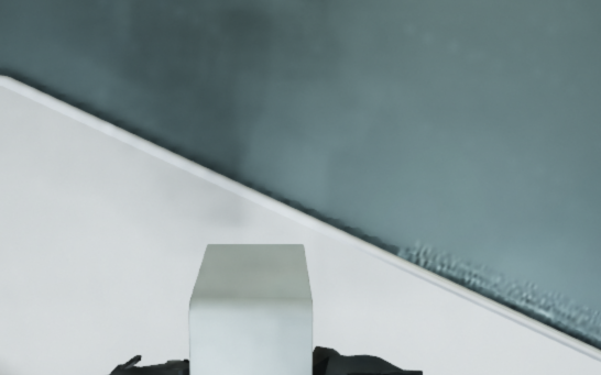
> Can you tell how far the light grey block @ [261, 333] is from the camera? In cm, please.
12.0 cm
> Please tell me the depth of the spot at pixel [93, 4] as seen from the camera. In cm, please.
19.3 cm
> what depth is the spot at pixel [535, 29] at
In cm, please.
19.3 cm
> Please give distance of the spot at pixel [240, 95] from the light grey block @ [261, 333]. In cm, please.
9.4 cm
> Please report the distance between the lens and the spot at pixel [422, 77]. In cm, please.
19.6 cm
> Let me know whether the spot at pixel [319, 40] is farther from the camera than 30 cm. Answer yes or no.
No
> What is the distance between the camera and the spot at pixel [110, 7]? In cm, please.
19.3 cm
